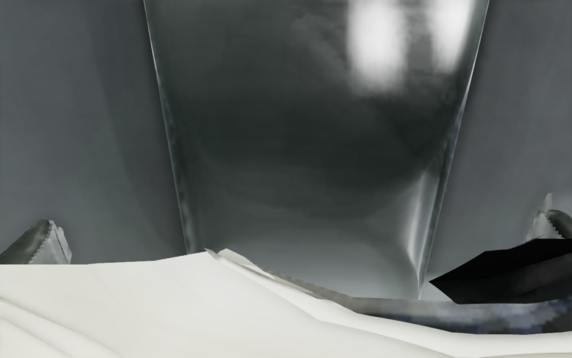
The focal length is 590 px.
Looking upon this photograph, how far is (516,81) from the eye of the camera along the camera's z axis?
0.117 meters

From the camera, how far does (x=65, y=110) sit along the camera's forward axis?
0.125 meters

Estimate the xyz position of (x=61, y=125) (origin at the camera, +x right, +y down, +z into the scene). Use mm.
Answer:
(-49, -12, 127)

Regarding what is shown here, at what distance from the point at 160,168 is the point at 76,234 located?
3.4cm

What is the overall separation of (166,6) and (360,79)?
0.031 meters

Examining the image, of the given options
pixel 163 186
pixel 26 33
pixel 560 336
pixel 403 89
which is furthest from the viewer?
pixel 163 186

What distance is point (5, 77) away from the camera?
4.71 inches

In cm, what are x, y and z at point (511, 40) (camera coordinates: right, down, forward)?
(4.3, -2.6, 11.1)

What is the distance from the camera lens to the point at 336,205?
10.5cm

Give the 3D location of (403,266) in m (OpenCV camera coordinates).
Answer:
(0.023, 0.017, 0.117)

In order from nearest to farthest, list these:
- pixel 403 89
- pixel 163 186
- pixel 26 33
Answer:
pixel 403 89 < pixel 26 33 < pixel 163 186

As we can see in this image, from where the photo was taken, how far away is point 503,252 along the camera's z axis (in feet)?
0.056

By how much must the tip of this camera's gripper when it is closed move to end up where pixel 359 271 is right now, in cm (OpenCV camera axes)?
(1.2, 0.7, 0.2)

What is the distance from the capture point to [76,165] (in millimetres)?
134

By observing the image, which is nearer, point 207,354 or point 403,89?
point 207,354

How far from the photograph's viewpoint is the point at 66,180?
13.8cm

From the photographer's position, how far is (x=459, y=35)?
8.8cm

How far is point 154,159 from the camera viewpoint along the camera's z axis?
5.22 inches

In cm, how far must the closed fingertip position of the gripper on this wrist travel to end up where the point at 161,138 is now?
3.8

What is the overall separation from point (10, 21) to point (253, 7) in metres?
0.054

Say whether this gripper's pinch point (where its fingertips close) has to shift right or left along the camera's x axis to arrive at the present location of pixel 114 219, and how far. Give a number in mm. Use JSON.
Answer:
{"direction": "left", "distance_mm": 45}

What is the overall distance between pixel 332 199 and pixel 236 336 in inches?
3.31

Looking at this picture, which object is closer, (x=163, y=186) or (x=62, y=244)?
(x=62, y=244)

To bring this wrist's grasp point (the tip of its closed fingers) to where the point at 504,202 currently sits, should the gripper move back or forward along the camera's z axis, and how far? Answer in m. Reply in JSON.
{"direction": "forward", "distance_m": 0.022}

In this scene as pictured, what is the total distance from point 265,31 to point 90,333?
0.073m

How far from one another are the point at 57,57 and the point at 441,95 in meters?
0.075

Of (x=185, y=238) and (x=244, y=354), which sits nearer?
(x=244, y=354)
